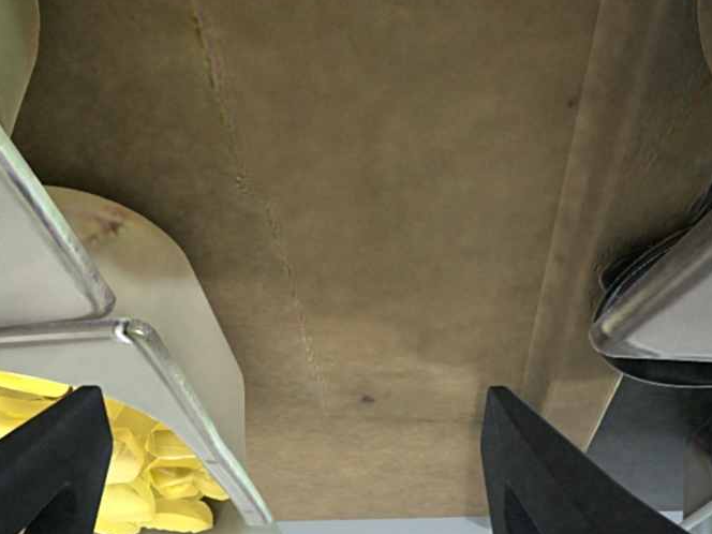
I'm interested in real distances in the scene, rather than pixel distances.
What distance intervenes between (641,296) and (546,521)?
0.237 ft

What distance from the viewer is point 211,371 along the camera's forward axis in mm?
308

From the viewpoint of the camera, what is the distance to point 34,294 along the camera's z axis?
6.84 inches

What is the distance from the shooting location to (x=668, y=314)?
0.136 metres

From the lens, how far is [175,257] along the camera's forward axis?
0.279 meters

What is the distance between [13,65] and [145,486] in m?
0.248

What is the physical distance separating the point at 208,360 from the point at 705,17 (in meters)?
0.242

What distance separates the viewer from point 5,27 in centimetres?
16.3

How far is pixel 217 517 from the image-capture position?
1.274ft

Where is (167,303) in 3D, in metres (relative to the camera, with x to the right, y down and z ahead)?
(-0.079, 0.015, 0.261)

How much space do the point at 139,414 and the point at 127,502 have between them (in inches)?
1.98

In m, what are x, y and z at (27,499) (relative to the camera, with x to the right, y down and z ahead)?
(-0.041, 0.029, 0.079)

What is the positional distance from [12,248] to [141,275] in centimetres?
9.7

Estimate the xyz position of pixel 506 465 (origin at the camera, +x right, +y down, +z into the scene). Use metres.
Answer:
(0.021, 0.028, 0.092)

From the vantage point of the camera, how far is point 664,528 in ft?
0.211

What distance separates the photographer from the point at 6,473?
0.074 metres

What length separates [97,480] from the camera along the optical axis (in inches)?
3.95

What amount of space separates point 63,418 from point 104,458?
1.9 centimetres
